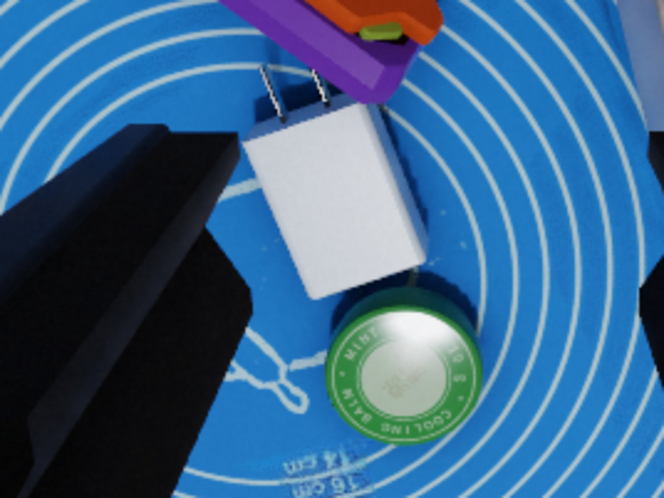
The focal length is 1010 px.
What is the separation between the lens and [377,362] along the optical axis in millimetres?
292

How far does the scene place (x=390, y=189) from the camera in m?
0.268

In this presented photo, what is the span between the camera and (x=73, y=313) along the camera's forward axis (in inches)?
2.84

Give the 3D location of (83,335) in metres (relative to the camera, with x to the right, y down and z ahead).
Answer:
(-0.016, 0.005, 0.069)

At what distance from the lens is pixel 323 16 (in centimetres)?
24.4

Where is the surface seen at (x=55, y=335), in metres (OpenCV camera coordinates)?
(-0.018, 0.005, 0.069)

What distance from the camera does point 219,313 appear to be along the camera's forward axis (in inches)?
4.22

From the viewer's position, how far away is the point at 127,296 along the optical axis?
0.076m

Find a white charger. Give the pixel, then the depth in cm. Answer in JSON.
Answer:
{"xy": [367, 234], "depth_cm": 27.3}

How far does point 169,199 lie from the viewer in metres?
0.091

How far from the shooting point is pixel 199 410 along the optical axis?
0.315 feet

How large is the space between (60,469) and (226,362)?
0.031 metres
